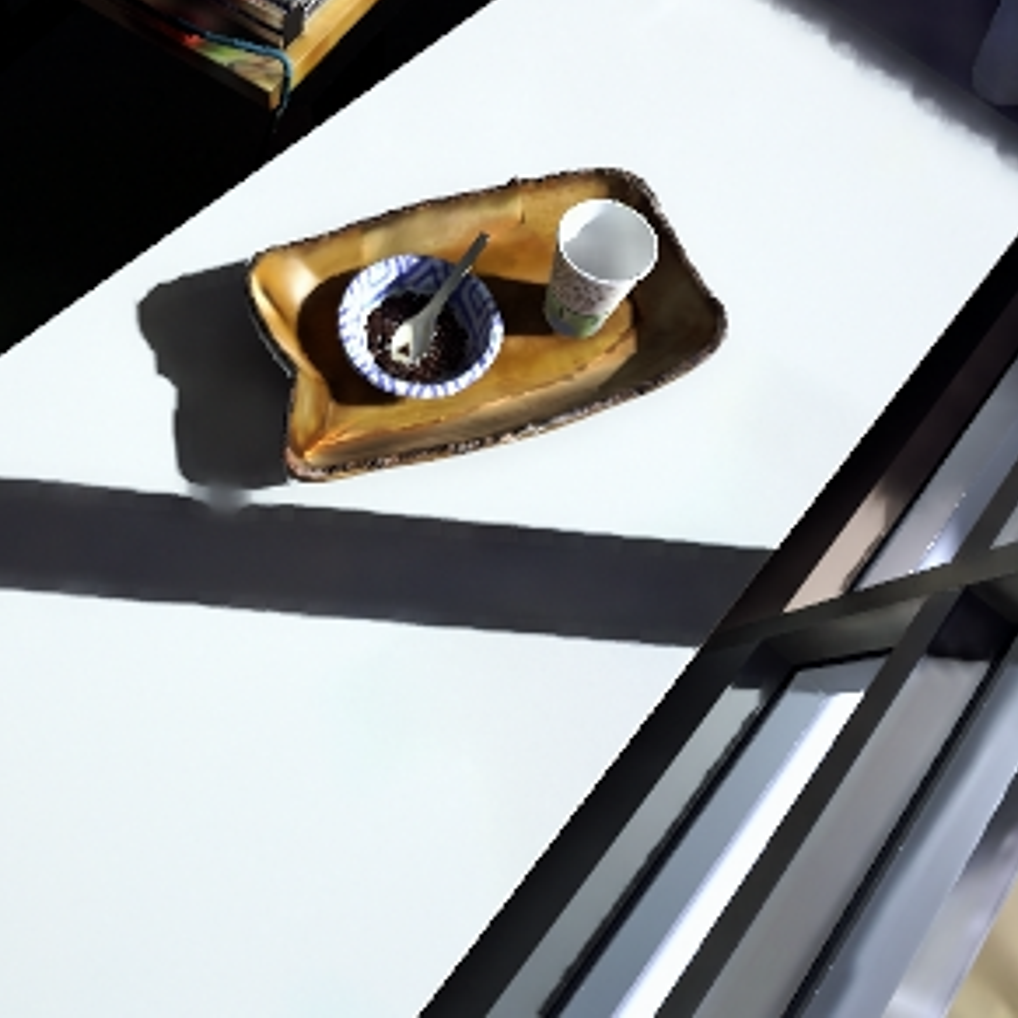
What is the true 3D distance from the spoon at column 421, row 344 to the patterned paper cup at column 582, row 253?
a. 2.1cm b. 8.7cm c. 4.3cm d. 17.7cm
d
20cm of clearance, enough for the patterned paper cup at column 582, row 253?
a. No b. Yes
b
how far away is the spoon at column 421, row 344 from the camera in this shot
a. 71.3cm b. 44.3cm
a
